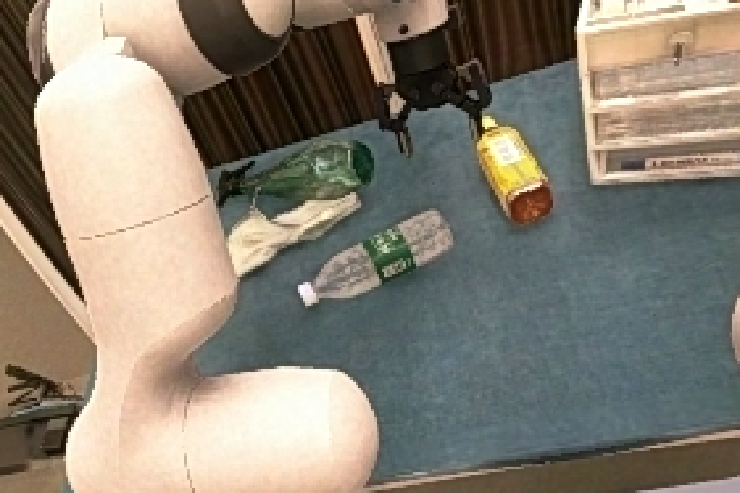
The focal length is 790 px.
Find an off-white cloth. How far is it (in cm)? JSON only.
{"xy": [312, 220], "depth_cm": 124.6}
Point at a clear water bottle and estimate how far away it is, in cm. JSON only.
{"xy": [383, 254], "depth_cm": 109.8}
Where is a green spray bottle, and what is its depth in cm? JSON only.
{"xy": [288, 180], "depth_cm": 127.6}
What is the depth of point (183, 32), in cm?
52.3
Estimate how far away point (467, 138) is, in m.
1.274
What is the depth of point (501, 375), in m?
0.968
